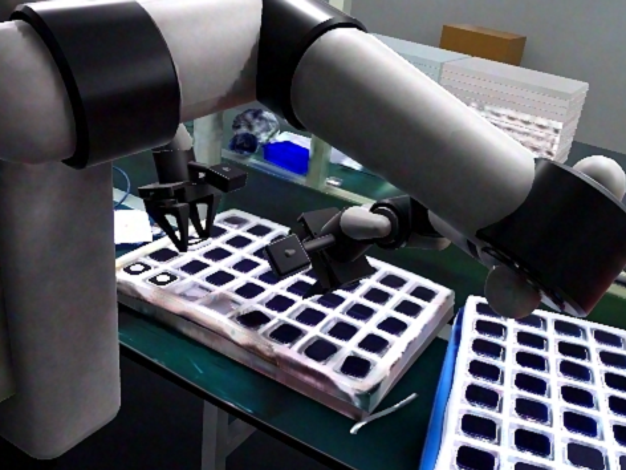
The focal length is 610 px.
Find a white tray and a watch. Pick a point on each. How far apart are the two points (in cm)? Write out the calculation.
White tray: pixel (452, 409), depth ~ 74.2 cm
Watch: pixel (581, 394), depth ~ 80.7 cm
Difference in the image plane ~ 17.8 cm
Depth difference = 80.7 - 74.2 = 6.5 cm
Distance = sqrt(difference in the image plane**2 + depth difference**2) = sqrt(17.8**2 + 6.5**2) = 18.9 cm
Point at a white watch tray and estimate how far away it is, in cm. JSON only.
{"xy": [200, 306], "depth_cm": 88.9}
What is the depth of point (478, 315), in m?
0.963
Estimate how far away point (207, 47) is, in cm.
38.7
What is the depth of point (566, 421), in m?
0.753
